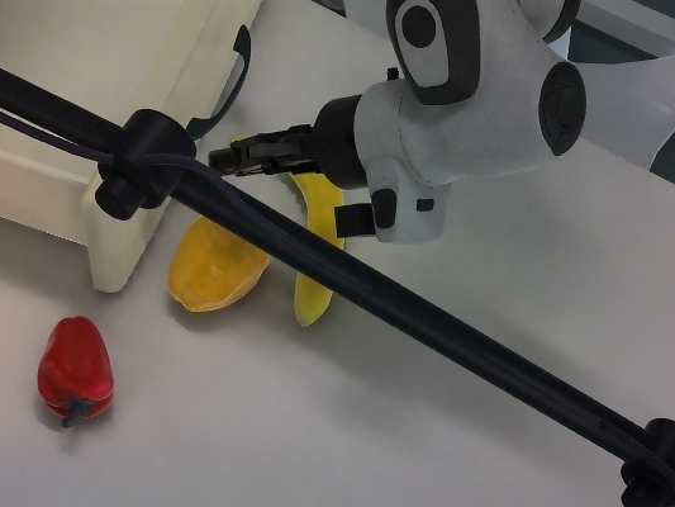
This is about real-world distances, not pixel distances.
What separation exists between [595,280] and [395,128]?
0.35 m

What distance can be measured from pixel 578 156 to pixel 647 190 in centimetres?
7.0

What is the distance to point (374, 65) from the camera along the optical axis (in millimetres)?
2639

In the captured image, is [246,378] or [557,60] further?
[246,378]

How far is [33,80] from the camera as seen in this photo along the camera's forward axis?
2600mm

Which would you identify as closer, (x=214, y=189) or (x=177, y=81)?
(x=214, y=189)

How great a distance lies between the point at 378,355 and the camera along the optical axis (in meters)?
2.49

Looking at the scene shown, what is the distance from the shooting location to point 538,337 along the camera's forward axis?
2502 millimetres

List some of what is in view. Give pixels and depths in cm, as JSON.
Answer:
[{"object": "red bell pepper", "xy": [85, 361], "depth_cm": 241.5}]

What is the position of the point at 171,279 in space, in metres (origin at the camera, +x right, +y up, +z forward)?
(-0.142, -0.022, 2.473)

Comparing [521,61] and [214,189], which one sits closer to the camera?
[214,189]

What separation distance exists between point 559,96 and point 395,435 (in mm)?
396

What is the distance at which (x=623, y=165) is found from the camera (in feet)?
8.50

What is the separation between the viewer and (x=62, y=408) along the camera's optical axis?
7.981 ft

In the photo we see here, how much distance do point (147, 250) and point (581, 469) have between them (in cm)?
42.8

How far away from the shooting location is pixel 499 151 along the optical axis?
2204mm

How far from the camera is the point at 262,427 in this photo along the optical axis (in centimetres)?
245.3

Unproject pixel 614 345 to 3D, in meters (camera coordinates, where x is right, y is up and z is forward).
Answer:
(0.240, -0.079, 2.499)
